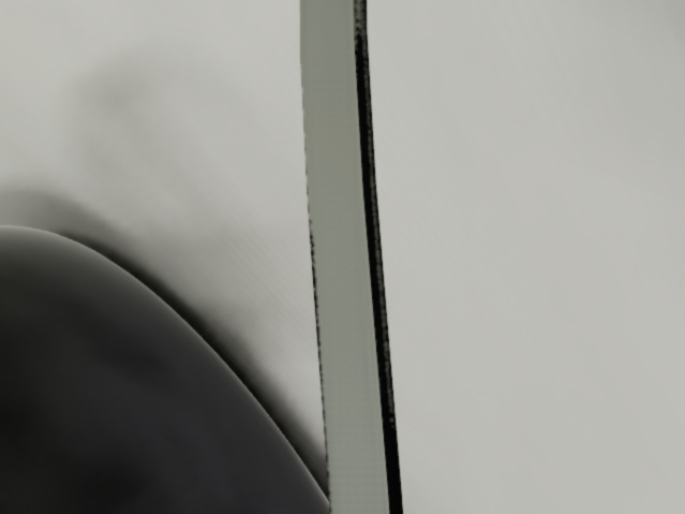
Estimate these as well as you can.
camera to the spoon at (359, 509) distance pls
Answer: Roughly 8.7 cm.
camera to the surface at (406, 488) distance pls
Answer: Roughly 31.1 cm.
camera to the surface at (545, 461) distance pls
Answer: Roughly 26.2 cm.
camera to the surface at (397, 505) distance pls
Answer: Roughly 8.3 cm.
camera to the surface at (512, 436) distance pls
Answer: Roughly 26.6 cm.
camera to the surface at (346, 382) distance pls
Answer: Roughly 8.7 cm.
